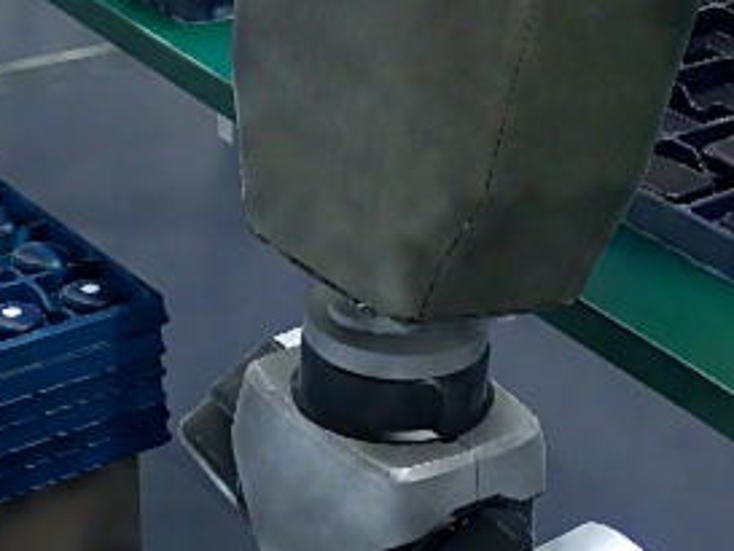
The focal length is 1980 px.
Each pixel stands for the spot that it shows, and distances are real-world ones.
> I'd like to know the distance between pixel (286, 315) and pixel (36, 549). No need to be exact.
Approximately 113 centimeters.
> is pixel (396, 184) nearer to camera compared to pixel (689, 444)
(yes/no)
Yes.
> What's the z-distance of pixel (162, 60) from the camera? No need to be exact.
The depth is 127 centimeters.
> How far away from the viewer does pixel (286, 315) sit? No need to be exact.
Depth: 251 centimeters.
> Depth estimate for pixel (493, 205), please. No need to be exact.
79 centimeters.
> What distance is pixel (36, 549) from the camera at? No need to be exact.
About 140 centimeters.
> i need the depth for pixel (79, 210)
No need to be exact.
The camera is 276 centimeters from pixel (79, 210).
